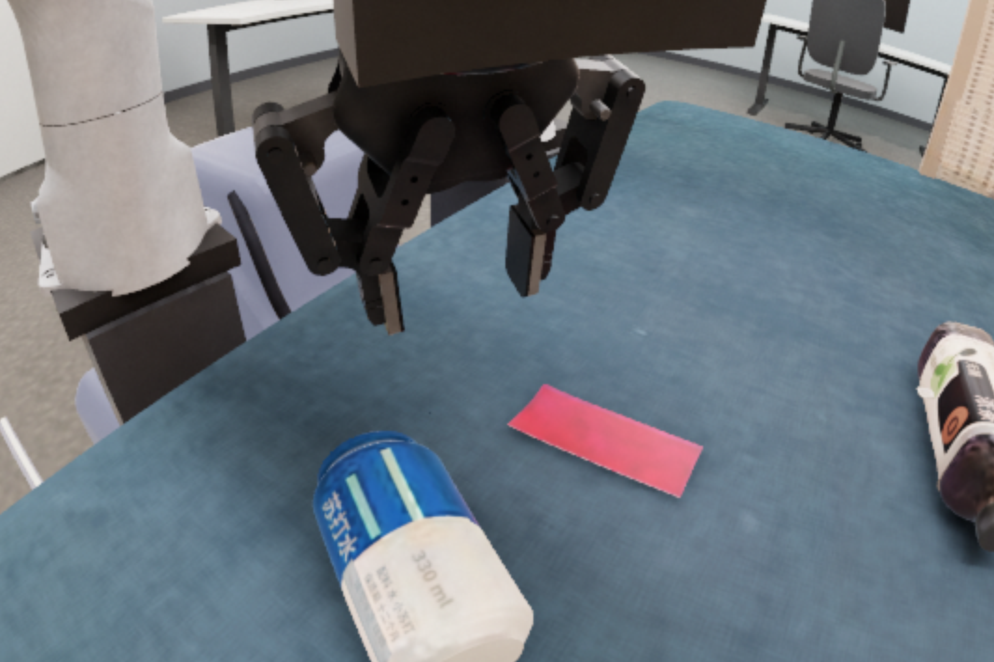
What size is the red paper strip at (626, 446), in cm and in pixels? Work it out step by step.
True span ≈ 10.8 cm
Edges: (527, 406), (691, 472)
Span in pixels = √((691 − 527)² + (472 − 406)²) = 177 px
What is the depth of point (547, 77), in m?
0.188
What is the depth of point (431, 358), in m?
0.402
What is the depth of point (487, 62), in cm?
10.2
